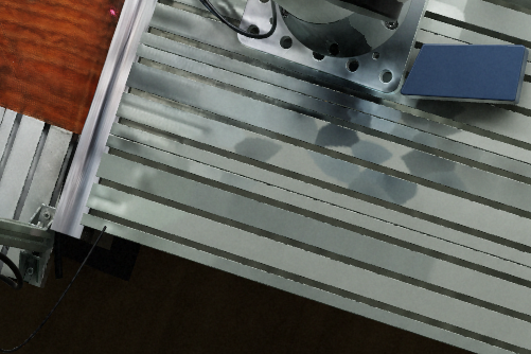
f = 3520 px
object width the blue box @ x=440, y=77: 7 cm
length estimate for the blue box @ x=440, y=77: 14 cm
